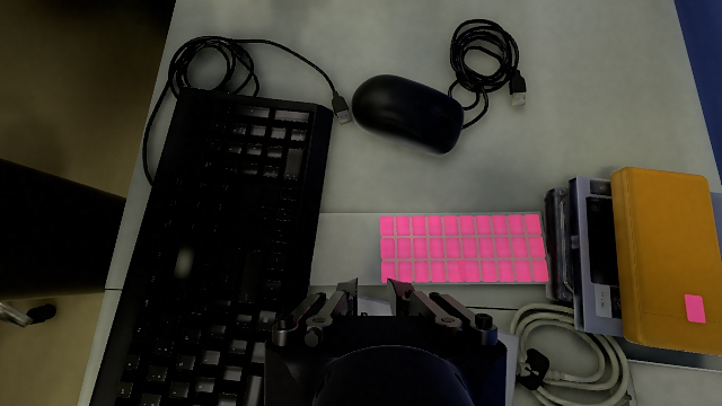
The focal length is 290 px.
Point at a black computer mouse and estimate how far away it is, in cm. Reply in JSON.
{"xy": [412, 117], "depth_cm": 26.5}
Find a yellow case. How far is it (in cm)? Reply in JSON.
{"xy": [653, 298], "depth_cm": 21.6}
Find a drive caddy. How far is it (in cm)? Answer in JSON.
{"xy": [600, 282], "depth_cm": 24.3}
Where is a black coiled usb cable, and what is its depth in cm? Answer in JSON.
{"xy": [516, 81], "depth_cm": 29.8}
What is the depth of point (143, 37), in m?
1.21
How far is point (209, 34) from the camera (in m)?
0.32
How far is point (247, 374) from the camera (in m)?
0.23
